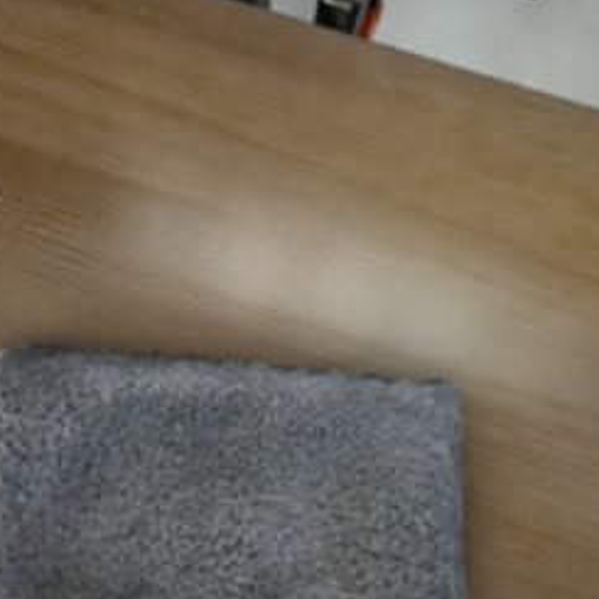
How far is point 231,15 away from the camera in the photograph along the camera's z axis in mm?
199

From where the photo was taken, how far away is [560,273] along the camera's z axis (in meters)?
0.18

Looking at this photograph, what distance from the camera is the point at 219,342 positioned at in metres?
0.16

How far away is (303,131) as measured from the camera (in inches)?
7.29

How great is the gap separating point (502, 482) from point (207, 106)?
20.7 cm

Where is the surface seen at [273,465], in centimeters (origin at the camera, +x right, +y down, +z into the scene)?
(-1.0, 6.0, 12.8)

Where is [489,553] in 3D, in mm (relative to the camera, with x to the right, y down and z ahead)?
(72, 100, 144)

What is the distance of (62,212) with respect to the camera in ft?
0.55

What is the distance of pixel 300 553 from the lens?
124 mm

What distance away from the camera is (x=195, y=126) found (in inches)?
7.16

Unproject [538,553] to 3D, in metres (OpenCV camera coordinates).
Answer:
(0.091, 0.101, 0.145)

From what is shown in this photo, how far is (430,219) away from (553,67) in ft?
4.06

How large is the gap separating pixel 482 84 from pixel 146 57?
0.16m

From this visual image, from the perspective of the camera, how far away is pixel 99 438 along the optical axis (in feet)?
0.41

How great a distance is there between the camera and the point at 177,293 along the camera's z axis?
0.529 ft

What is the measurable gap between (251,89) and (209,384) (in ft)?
0.47
